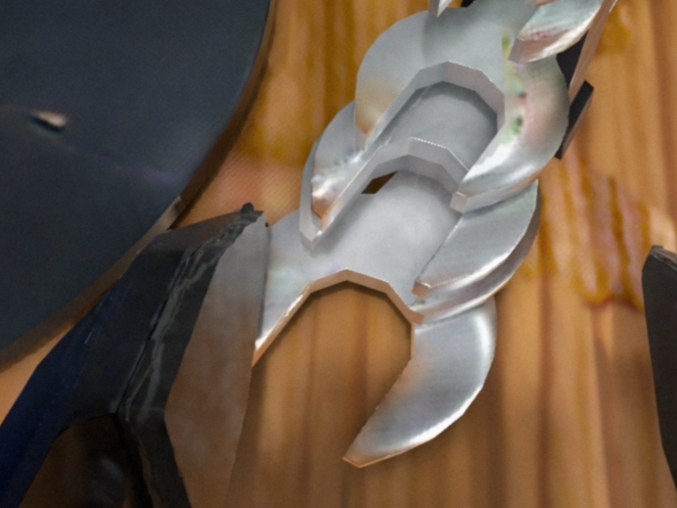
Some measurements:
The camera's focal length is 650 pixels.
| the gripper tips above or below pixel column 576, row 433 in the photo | above |
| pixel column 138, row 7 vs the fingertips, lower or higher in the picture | higher |
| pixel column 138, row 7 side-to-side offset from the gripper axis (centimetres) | left 6.2 |
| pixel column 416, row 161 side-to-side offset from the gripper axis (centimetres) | left 0.6 |
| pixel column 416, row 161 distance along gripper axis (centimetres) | 0.9 |
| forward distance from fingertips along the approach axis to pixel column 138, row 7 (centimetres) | 3.8 |
